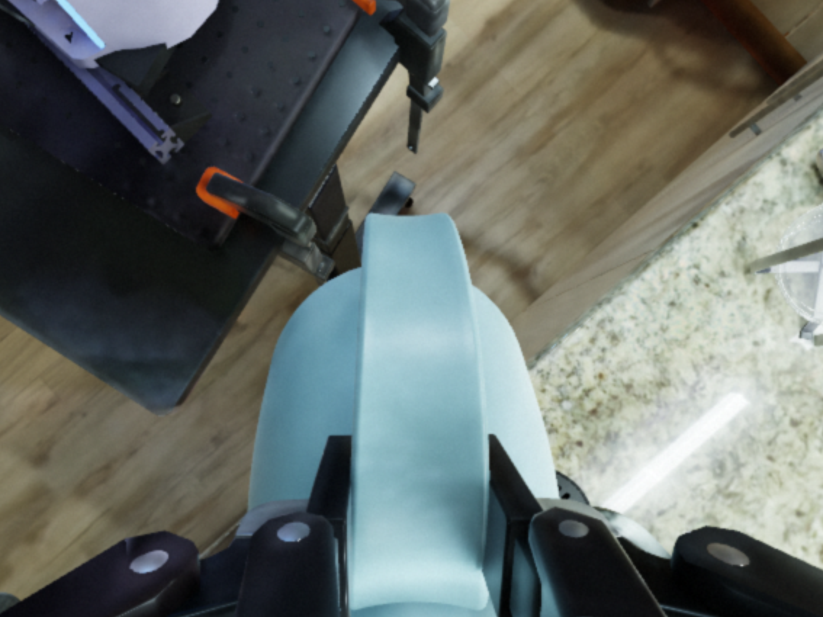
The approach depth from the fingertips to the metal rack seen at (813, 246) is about 24.3 cm.
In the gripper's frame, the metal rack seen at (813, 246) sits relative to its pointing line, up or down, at 6.0 cm up.
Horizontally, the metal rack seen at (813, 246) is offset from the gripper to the right.
